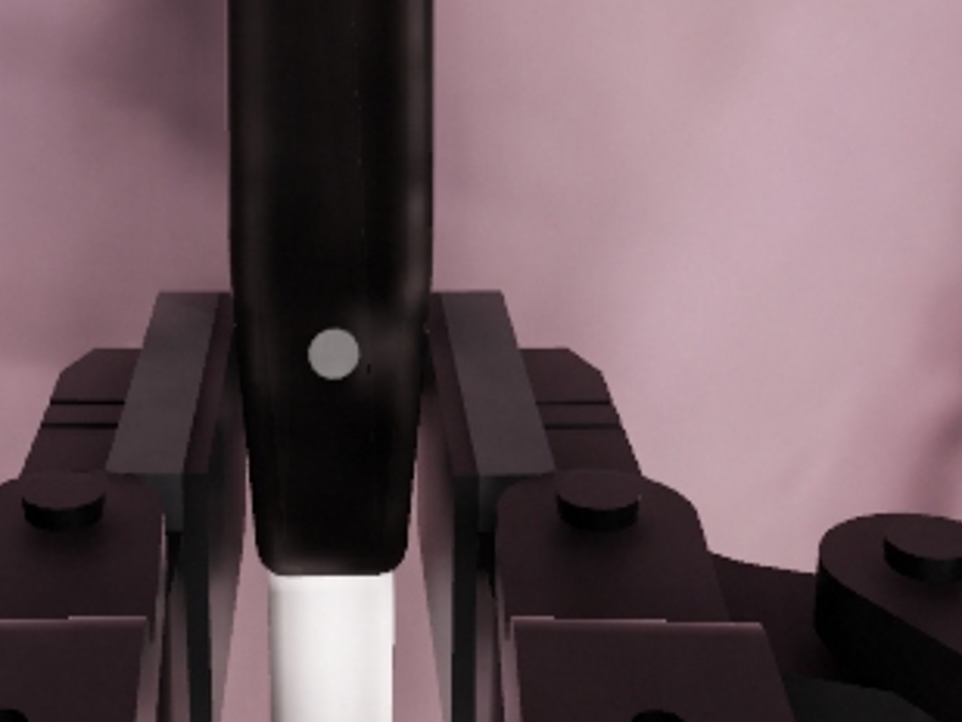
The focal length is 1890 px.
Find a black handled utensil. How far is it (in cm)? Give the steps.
Pixel: (312, 247)
Edges: (227, 93), (435, 93)
Apparent size = 435 − 227 = 208 px
Actual size ≈ 1.6 cm
Depth = focal length × actual size / apparent size = 1890 × 1.6 / 208 = 14.5 cm
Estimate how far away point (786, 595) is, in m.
0.113
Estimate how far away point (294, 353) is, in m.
0.146
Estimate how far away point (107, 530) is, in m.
0.112
